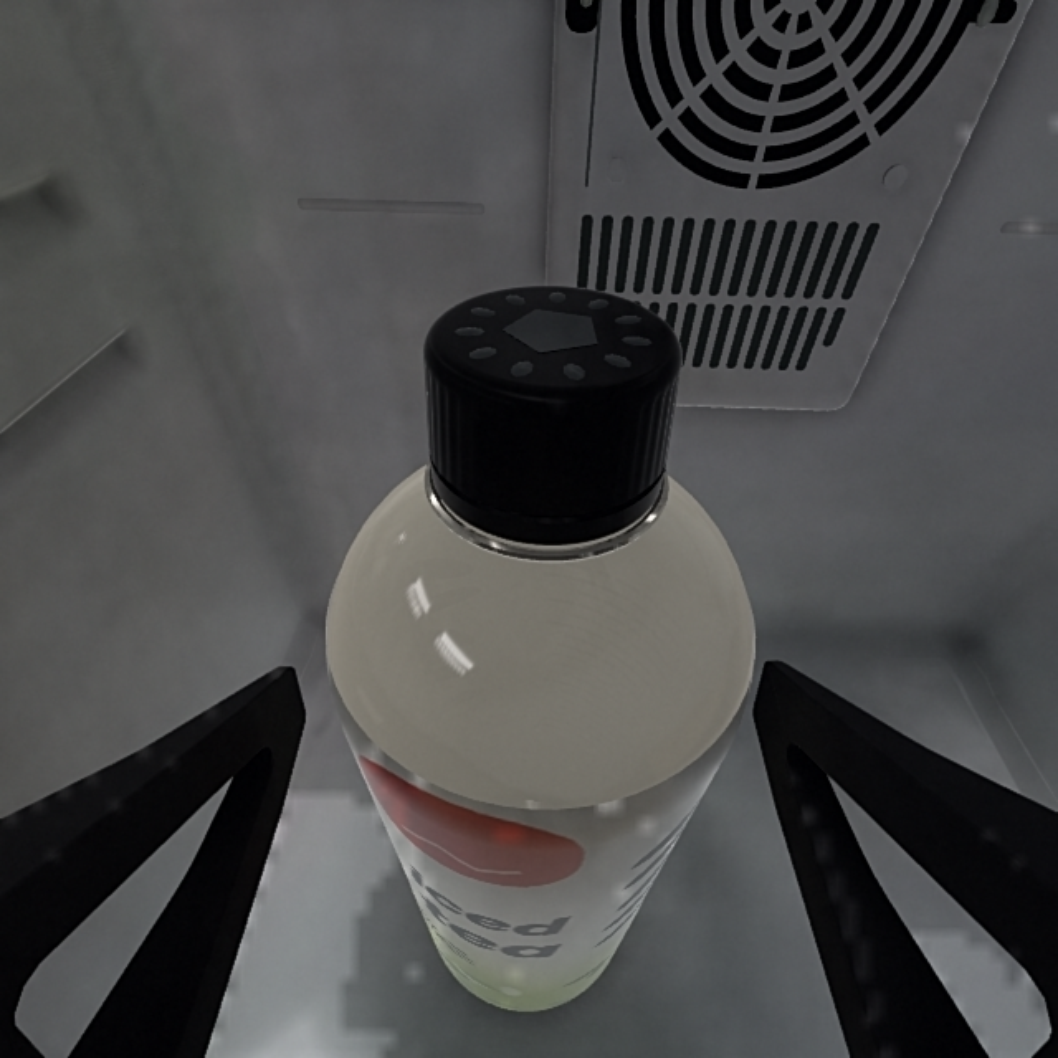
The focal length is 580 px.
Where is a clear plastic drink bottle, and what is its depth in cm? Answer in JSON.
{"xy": [533, 848], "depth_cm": 7.9}
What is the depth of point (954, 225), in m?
0.172
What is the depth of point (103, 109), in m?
0.152
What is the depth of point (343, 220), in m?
0.177
